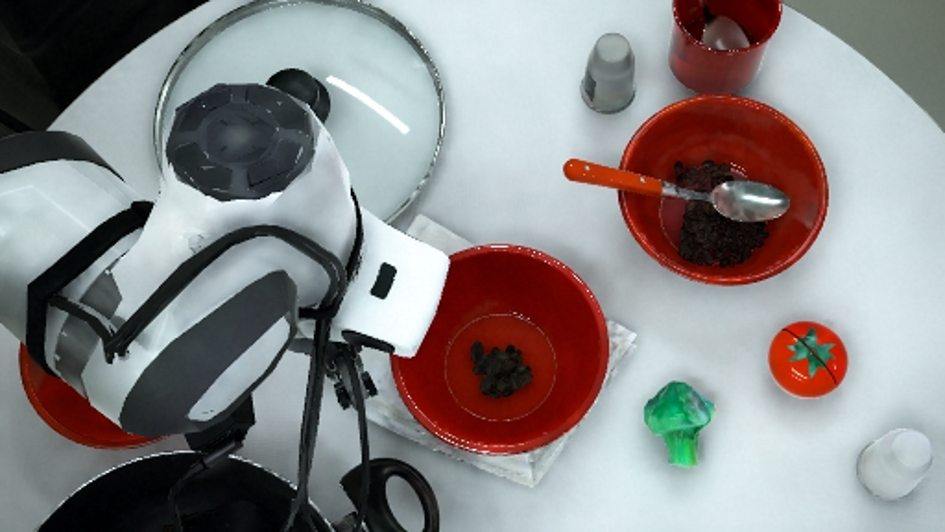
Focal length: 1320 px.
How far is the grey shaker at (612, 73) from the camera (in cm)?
107.8
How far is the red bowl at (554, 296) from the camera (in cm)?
100.1
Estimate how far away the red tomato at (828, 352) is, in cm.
97.6
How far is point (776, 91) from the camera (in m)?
1.111
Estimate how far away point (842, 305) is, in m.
1.040
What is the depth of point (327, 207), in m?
0.652
